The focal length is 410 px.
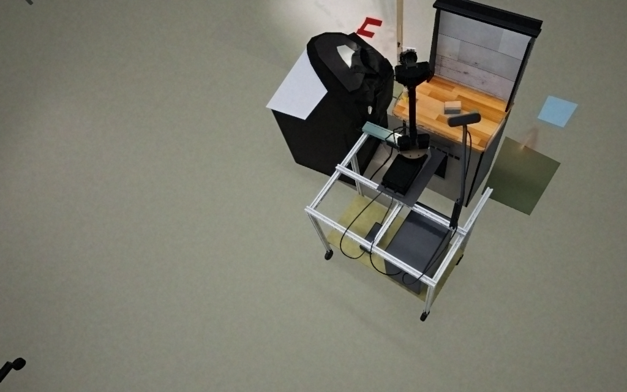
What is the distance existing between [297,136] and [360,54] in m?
0.482

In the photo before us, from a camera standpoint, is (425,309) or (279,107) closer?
(425,309)

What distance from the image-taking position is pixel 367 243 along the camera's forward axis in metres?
1.466

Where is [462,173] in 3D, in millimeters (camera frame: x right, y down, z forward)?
(432, -66, 1198)

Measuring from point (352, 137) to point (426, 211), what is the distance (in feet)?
1.824

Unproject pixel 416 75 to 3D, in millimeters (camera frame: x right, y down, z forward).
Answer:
(304, -355, 1221)

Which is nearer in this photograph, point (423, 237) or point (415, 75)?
point (415, 75)

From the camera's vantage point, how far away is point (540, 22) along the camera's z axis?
4.148 ft

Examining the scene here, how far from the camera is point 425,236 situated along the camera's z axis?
151.7 cm

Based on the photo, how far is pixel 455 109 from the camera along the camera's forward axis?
63.74 inches

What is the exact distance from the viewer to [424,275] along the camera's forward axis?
1.374 m

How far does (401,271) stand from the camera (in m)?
1.556

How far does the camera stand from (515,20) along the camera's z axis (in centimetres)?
131.0

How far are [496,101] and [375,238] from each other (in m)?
0.738

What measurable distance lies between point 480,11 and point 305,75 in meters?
0.835

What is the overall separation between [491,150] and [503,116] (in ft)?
0.617

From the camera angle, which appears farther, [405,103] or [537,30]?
[405,103]

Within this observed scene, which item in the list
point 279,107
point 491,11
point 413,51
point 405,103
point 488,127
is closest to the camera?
point 491,11

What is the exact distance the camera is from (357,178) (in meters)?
1.582

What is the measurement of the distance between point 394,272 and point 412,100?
0.705 metres

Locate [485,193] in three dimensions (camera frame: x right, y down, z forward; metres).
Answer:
(0.613, -0.008, 1.477)

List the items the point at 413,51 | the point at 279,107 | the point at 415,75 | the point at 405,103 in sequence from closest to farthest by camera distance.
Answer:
the point at 415,75 < the point at 413,51 < the point at 405,103 < the point at 279,107

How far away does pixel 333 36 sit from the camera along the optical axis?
199.5cm
